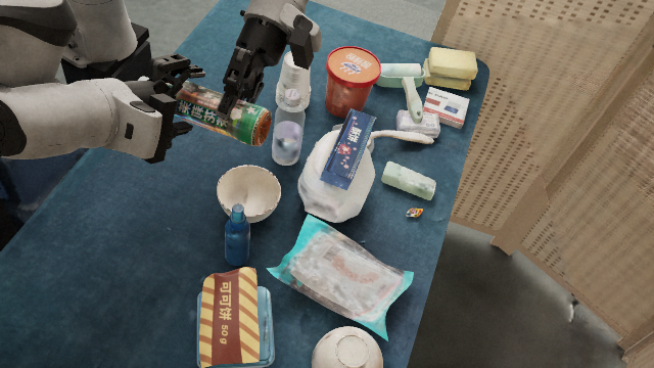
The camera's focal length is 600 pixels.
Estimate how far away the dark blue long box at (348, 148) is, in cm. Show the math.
Real size ≈ 5.2 cm
Opposite edges: (335, 143), (362, 154)
Size in the image = sqrt((362 - 335)^2 + (154 - 143)^2) = 29 px
Depth = focal length * real size / size in the image = 600 * 5.2 / 29 = 107.6 cm
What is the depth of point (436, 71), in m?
1.373
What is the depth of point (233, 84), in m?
0.889
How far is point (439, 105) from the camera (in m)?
1.347
